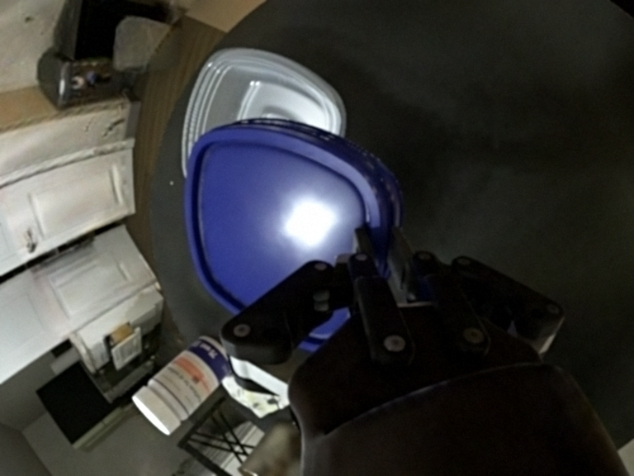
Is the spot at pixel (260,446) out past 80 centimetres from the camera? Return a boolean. false
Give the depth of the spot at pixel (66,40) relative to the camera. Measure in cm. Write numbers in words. eighty-seven centimetres
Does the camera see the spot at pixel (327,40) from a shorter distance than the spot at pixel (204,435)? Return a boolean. true
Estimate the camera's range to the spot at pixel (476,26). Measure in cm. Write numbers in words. eighteen centimetres
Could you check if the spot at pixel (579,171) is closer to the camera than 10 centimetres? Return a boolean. false
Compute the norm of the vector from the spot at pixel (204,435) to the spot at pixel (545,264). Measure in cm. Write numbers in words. one hundred thirty-six centimetres
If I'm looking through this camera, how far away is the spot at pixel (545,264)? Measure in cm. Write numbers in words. twenty-three centimetres
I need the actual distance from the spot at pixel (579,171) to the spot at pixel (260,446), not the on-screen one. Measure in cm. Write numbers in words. seventy-two centimetres
